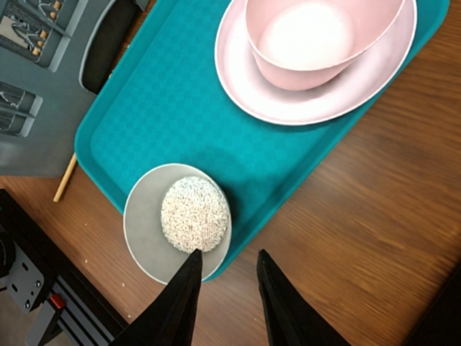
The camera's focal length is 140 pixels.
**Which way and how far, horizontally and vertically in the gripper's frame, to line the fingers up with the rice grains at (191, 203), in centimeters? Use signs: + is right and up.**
[-4.8, -1.4]

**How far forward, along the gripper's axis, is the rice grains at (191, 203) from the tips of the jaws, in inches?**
3.2

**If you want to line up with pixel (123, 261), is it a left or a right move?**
left

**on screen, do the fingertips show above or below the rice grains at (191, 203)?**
below

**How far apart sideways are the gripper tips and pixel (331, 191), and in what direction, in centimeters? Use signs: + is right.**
11.3

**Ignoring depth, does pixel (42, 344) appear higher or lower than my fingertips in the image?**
lower

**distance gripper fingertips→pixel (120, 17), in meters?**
0.365

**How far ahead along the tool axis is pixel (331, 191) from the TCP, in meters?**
0.076

